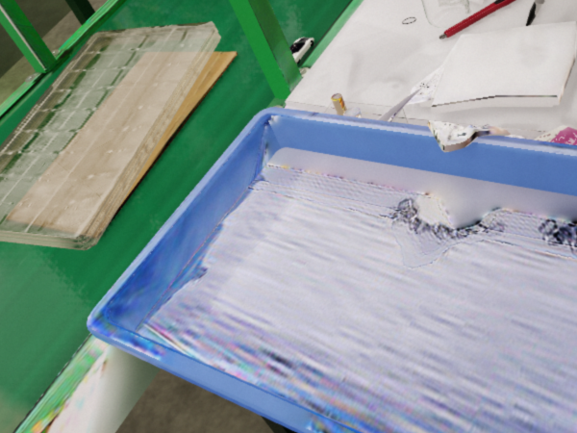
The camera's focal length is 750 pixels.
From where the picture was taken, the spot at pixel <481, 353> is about 68.3 cm away.
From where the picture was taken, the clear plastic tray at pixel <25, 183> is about 119.9 cm away.
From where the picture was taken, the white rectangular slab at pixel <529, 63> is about 91.3 cm away.
